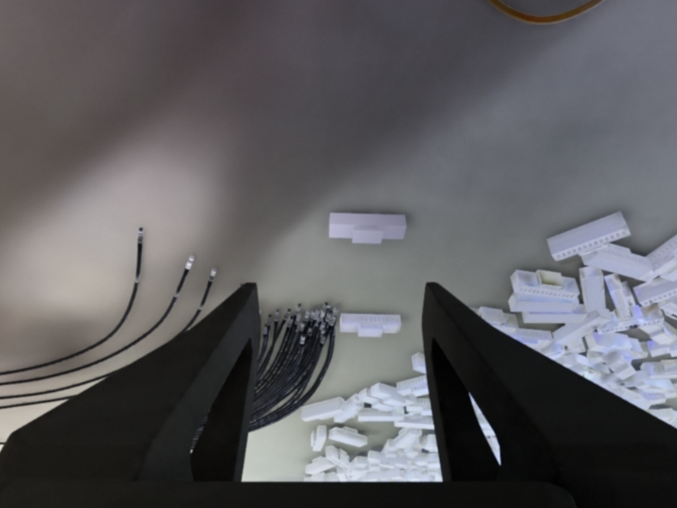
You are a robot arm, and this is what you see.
Looking at this photo, is the white connector housing at pixel 350,226 farther from the camera than the spot at 454,357?
Answer:
yes
Which would the camera see as farther away: the spot at 466,122 or the spot at 174,409? Answer in a sentence.
Answer:
The spot at 466,122, it's more distant.
Which is farther away in this picture, the spot at 46,396 or the spot at 416,210? Answer in a sentence.
Answer:
The spot at 46,396 is farther.
